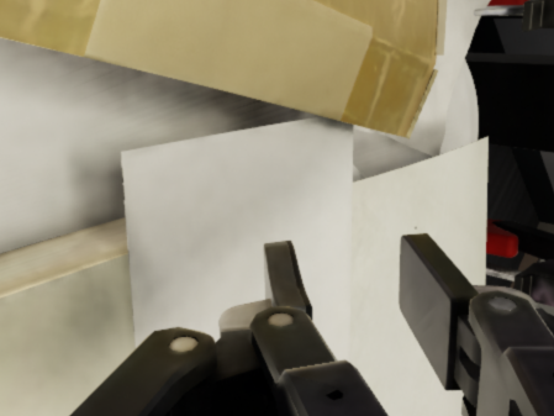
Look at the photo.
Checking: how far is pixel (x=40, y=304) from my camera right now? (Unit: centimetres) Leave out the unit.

23.6

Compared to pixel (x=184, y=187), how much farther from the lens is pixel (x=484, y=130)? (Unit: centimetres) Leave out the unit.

37.8

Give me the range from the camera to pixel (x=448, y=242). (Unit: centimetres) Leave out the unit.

43.4

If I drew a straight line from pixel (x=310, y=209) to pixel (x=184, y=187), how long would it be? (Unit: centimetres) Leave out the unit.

8.1

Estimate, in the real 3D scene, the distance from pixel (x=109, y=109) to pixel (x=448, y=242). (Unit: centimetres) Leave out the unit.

24.3

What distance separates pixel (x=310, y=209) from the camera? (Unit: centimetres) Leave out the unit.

33.4

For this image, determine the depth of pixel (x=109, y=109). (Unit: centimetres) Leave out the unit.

28.8

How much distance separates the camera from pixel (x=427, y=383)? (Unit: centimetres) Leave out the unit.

44.3

